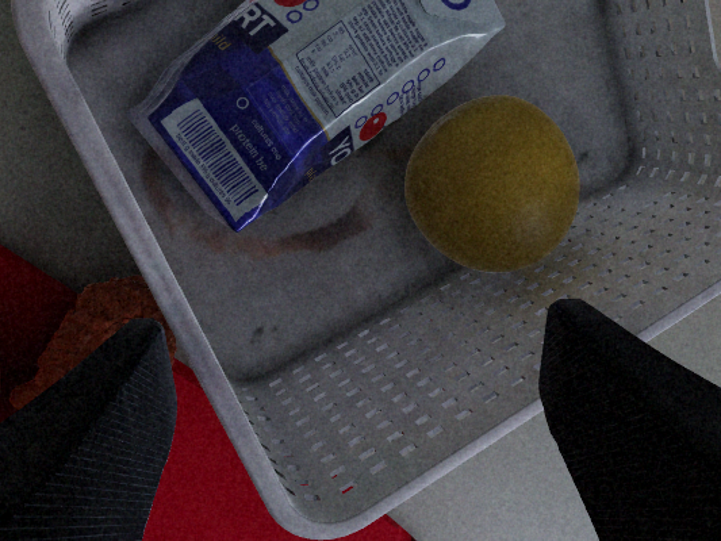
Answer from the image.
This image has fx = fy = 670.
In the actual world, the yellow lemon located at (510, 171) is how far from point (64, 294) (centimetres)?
14.4 cm
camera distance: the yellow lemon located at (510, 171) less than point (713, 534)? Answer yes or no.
no
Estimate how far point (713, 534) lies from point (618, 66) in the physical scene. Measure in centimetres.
24.4 cm
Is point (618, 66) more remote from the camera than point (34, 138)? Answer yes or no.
yes
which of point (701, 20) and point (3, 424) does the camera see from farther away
point (701, 20)
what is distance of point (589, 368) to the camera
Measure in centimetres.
10.6 cm
